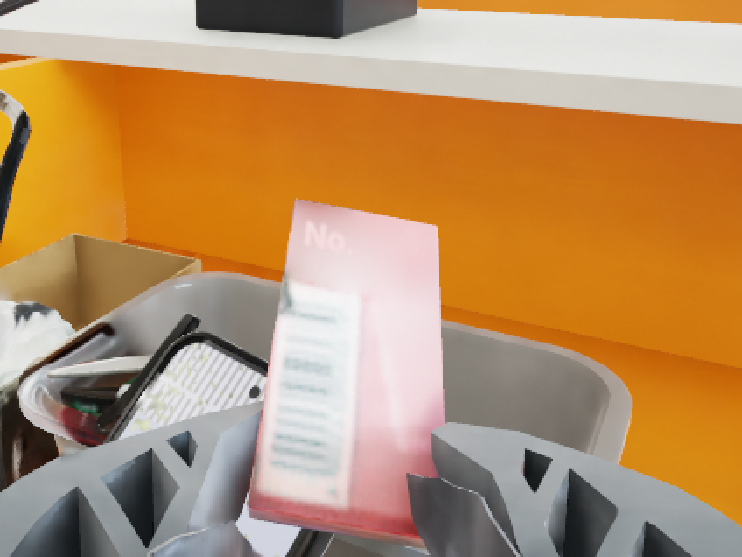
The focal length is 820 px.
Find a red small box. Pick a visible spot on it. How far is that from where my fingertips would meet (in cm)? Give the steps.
Where the fingertips would meet: pixel (346, 467), depth ≈ 12.0 cm
Red small box: pixel (356, 437), depth ≈ 11.6 cm
Forward = object depth − fingertip depth = 11.6 − 12.0 = -0.4 cm
Right of the fingertips ≈ 0.1 cm
Down from the fingertips ≈ -0.6 cm
Distance = √(forward² + right² + down²) = √((-0.4)² + 0.1² + (-0.6)²) = 0.7 cm
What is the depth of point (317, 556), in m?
0.20
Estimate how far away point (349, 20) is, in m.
0.52
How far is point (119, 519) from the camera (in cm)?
7.9
